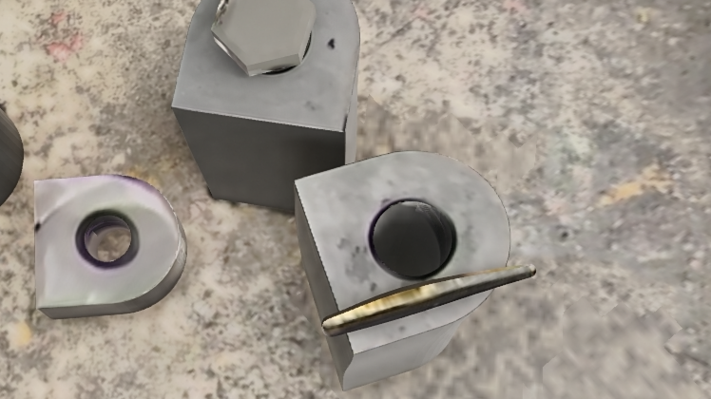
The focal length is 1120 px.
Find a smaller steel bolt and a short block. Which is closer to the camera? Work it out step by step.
Smaller steel bolt: pixel (243, 28), depth ≈ 86.3 cm
Short block: pixel (85, 217), depth ≈ 110.5 cm
Compare the depths: 86.3 < 110.5
Closer to the camera: smaller steel bolt
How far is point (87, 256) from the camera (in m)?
1.095
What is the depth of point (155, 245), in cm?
109.6
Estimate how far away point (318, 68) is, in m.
0.881
